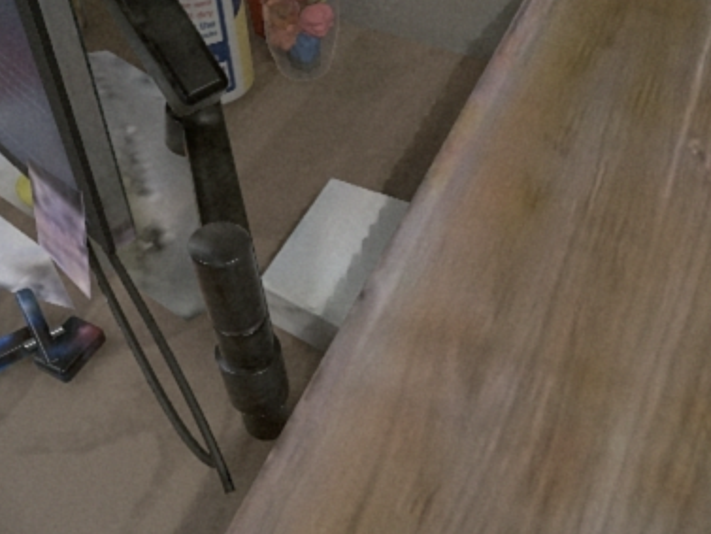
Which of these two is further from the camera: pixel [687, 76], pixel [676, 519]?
Pixel [687, 76]
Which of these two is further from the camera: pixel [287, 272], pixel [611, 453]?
Pixel [287, 272]
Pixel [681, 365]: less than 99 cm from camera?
Yep
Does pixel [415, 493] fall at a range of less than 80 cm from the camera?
Yep
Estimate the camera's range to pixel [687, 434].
40.6 cm
